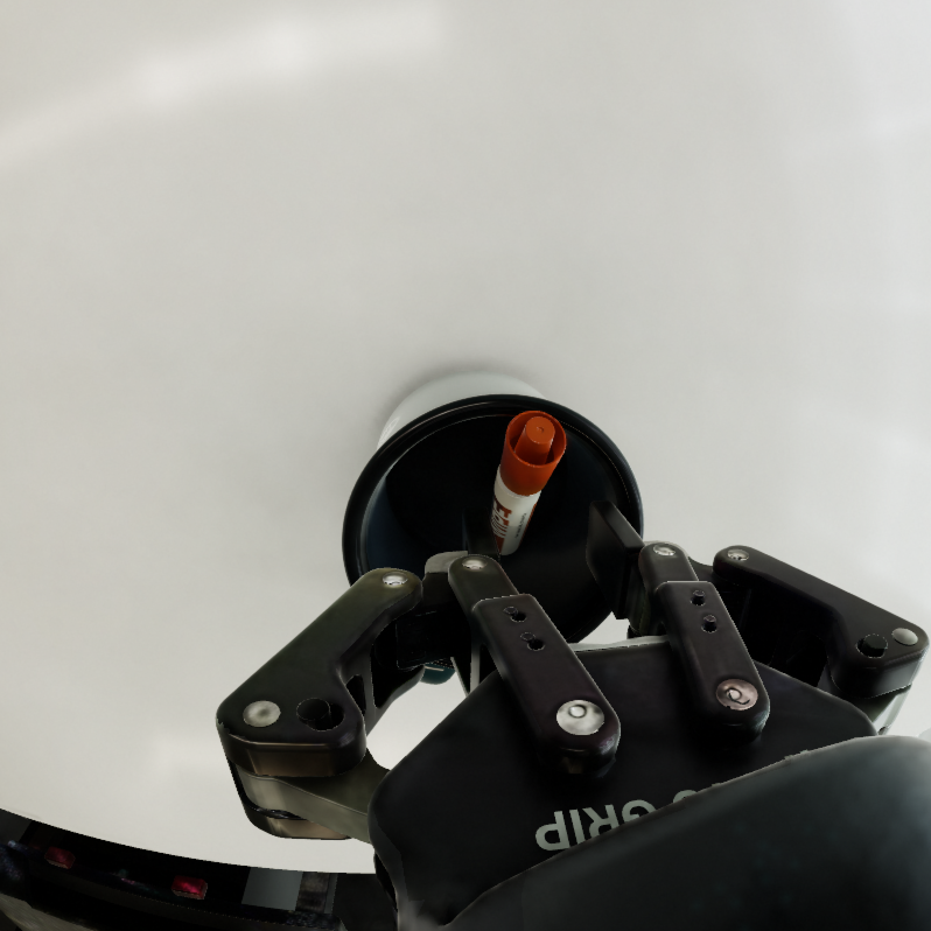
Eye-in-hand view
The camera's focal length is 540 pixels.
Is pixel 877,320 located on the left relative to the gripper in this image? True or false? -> False
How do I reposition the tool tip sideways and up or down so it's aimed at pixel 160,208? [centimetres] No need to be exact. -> Left by 17 cm, then up by 12 cm
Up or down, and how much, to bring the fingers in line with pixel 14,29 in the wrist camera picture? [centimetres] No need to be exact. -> Up by 27 cm
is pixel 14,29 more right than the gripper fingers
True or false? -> False
